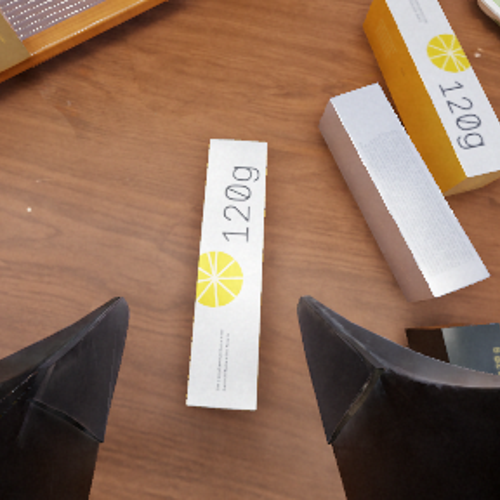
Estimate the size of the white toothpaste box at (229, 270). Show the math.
Real span ≈ 18.4 cm
Edge pixels: (221, 407), (238, 140)
Apparent span = √((238 − 221)² + (407 − 140)²) = 268 px
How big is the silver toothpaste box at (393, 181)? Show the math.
Real span ≈ 16.6 cm
Edge pixels: (347, 92), (450, 291)
Apparent span = √((450 − 347)² + (291 − 92)²) = 224 px
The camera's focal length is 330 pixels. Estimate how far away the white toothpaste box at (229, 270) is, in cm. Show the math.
Distance from the camera = focal length × real span / apparent span = 330 × 18.4 / 268 = 22.7 cm
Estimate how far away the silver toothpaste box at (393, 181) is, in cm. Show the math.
Distance from the camera = focal length × real span / apparent span = 330 × 16.6 / 224 = 24.5 cm
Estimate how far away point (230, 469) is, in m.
0.23
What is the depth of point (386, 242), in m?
0.25
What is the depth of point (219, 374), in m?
0.21
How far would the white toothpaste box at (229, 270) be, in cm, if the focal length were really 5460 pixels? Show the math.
Distance from the camera = focal length × real span / apparent span = 5460 × 18.4 / 268 = 374.9 cm
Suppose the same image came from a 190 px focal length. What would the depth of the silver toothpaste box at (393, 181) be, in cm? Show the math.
Distance from the camera = focal length × real span / apparent span = 190 × 16.6 / 224 = 14.1 cm
